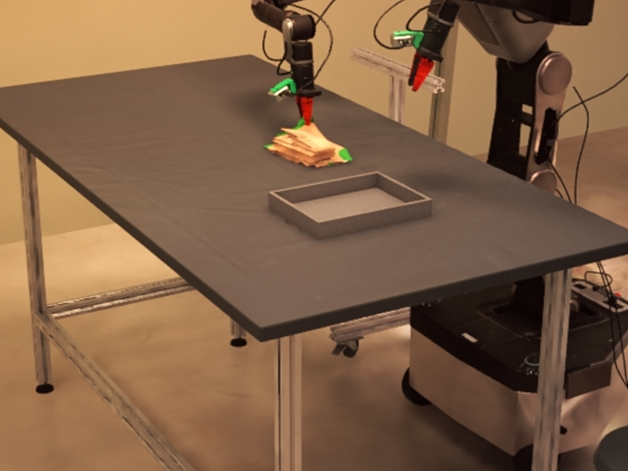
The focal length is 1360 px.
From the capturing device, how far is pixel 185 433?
152.45 inches

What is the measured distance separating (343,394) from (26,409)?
945mm

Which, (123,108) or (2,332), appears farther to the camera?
(2,332)

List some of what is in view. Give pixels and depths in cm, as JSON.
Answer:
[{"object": "box", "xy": [324, 204], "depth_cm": 295.3}]

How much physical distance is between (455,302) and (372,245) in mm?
1204

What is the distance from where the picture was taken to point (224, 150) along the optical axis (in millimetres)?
3320

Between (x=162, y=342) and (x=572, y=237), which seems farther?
(x=162, y=342)

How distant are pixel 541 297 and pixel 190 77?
119.0 cm

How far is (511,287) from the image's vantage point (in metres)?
4.001

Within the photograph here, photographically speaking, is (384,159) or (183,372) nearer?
(384,159)

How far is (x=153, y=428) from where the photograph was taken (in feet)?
11.000

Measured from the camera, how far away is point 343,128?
3498 millimetres

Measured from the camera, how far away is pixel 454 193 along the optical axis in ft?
9.963

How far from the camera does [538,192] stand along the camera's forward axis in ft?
9.993

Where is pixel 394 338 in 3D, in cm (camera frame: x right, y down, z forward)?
(26.3, 33.7, 446.3)

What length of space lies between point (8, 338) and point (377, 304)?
2.260 metres

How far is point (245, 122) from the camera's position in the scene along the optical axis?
11.621 ft

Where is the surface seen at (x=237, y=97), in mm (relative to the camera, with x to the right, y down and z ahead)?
(-213, -385, 3774)
